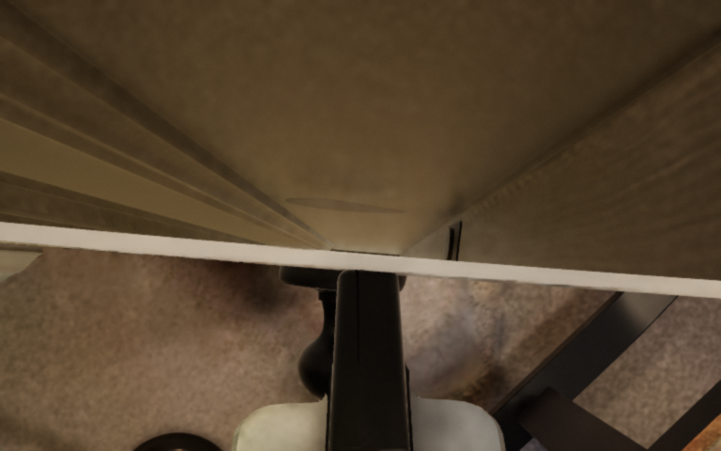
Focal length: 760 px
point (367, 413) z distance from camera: 3.8 inches
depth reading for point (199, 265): 51.2 inches
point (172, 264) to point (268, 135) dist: 44.8 inches
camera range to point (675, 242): 4.1 inches
